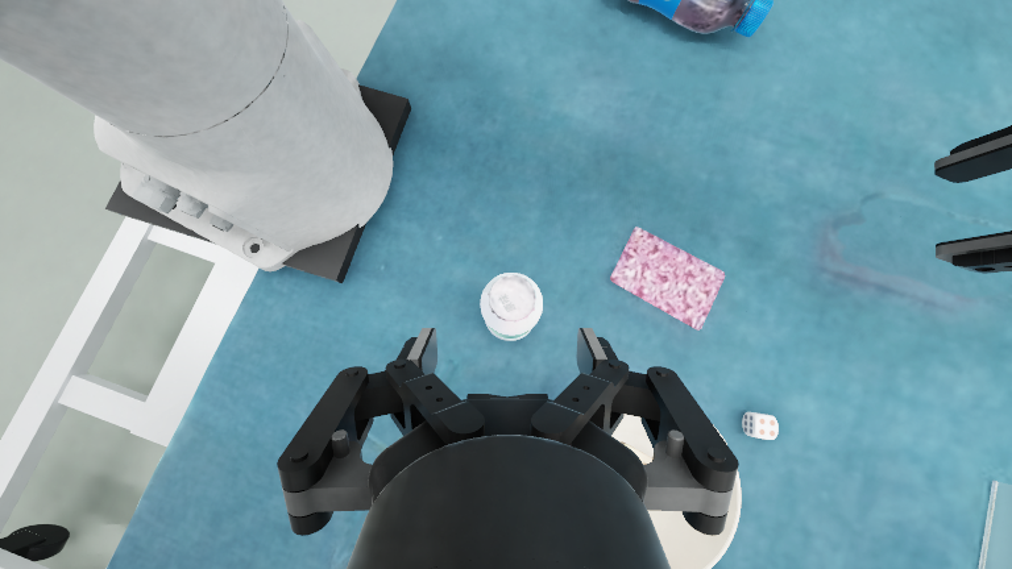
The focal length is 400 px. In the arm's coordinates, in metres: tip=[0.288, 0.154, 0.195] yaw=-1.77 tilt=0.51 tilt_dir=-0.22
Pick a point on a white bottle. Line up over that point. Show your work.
White bottle: at (500, 306)
Spot straight below the gripper: (505, 348)
Gap right in the image: about -0.004 m
Gap up in the image: about 0.019 m
Image right, in the arm's axes = (cos(yaw), sin(yaw)) = (cos(-1.77), sin(-1.77)) = (-0.198, -0.980)
Image up, in the arm's axes = (-sin(yaw), cos(yaw)) = (0.980, -0.198)
Move = gap right * image right + gap up * image up = -0.004 * (-0.198, -0.980) + 0.019 * (0.980, -0.198) = (0.019, 0.000) m
Goal = tip + move = (0.288, 0.154) + (0.019, 0.000) = (0.307, 0.154) m
Length of the move = sqrt(0.019^2 + 0.000^2) = 0.019 m
Lined up before moving (within 0.02 m)? 0.019 < 0.02, so yes
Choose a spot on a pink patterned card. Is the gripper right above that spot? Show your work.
Pink patterned card: at (658, 270)
Spot straight below the gripper: (505, 348)
Gap right in the image: about 0.130 m
Gap up in the image: about 0.064 m
Image right, in the arm's axes = (cos(yaw), sin(yaw)) = (cos(-1.77), sin(-1.77)) = (-0.198, -0.980)
Image up, in the arm's axes = (-sin(yaw), cos(yaw)) = (0.980, -0.198)
Move = gap right * image right + gap up * image up = 0.130 * (-0.198, -0.980) + 0.064 * (0.980, -0.198) = (0.037, -0.140) m
Goal = tip + move = (0.288, 0.154) + (0.037, -0.140) = (0.325, 0.014) m
Length of the move = sqrt(0.037^2 + (-0.140)^2) = 0.145 m
Lined up (within 0.02 m)? 0.145 >= 0.02, so no
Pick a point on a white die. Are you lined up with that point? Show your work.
White die: at (753, 427)
Spot straight below the gripper: (505, 348)
Gap right in the image: about 0.188 m
Gap up in the image: about -0.060 m
Image right, in the arm's axes = (cos(yaw), sin(yaw)) = (cos(-1.77), sin(-1.77)) = (-0.198, -0.980)
Image up, in the arm's axes = (-sin(yaw), cos(yaw)) = (0.980, -0.198)
Move = gap right * image right + gap up * image up = 0.188 * (-0.198, -0.980) + (-0.060) * (0.980, -0.198) = (-0.096, -0.172) m
Goal = tip + move = (0.288, 0.154) + (-0.096, -0.172) = (0.192, -0.018) m
Length of the move = sqrt((-0.096)^2 + (-0.172)^2) = 0.197 m
Lined up (within 0.02 m)? 0.197 >= 0.02, so no
